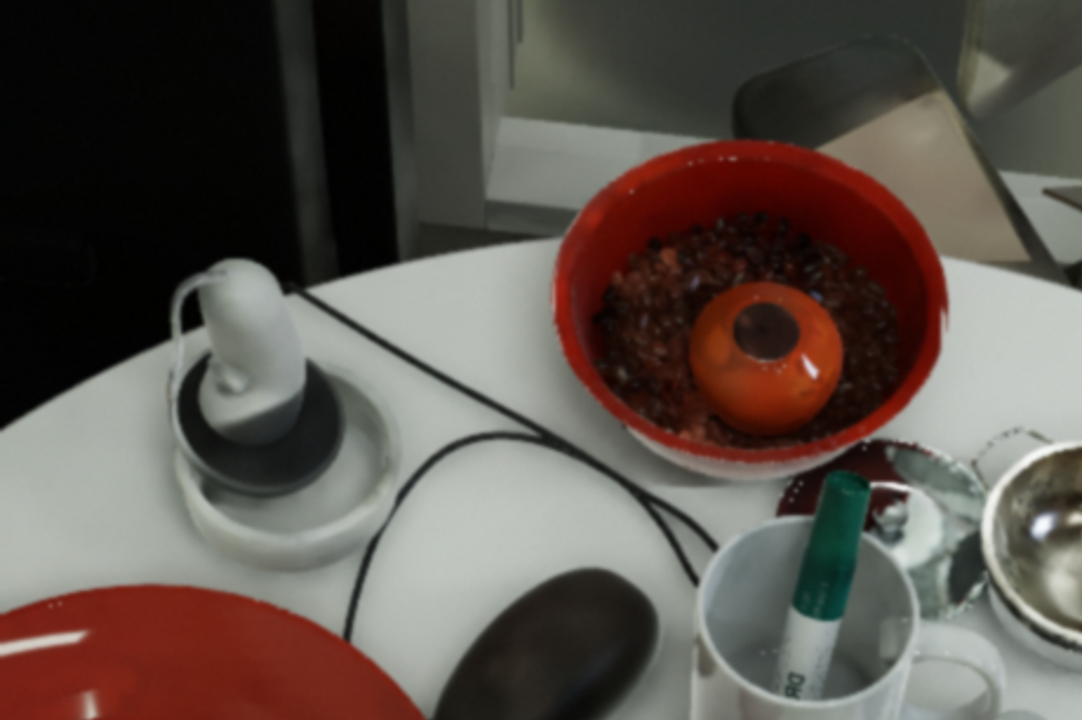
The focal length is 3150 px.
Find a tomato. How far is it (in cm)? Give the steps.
Position in the image: (786, 375)
Endpoints: (710, 301), (818, 409)
Apparent size = √((818 - 710)² + (409 - 301)²) = 153 px
Real size ≈ 6.3 cm
Depth = focal length × real size / apparent size = 3150 × 6.3 / 153 = 129.7 cm
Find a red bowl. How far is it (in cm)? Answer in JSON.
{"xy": [751, 172], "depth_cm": 133.2}
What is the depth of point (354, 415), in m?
1.306
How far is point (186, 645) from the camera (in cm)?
124.2
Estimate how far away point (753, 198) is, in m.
1.341
